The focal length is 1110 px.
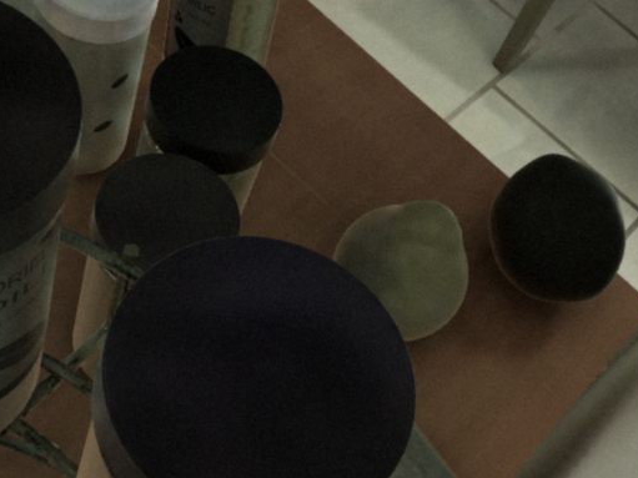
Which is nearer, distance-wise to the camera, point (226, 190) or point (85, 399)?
point (226, 190)

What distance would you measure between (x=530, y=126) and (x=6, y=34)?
63.82 inches

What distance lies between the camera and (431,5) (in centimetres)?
182.5

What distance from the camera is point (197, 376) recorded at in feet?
0.48

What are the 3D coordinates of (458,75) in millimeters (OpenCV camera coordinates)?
(220, -258, 1757)

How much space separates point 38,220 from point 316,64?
13.78 inches

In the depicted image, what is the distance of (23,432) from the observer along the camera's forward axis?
230mm

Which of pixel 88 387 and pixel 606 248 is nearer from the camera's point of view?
pixel 88 387

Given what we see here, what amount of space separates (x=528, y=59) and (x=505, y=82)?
0.08m

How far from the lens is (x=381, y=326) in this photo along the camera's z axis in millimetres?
159

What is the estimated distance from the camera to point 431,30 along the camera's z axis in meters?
1.79

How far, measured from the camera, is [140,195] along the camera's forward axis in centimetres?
33.2

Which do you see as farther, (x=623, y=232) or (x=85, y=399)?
(x=623, y=232)

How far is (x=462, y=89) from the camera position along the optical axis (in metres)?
1.74

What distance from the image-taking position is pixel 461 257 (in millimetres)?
402

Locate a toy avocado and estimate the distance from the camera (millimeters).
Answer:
(562, 245), 424 millimeters

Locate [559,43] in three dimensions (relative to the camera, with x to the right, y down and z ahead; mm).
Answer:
(402, -327, 1859)

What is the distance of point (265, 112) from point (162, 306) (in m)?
0.22
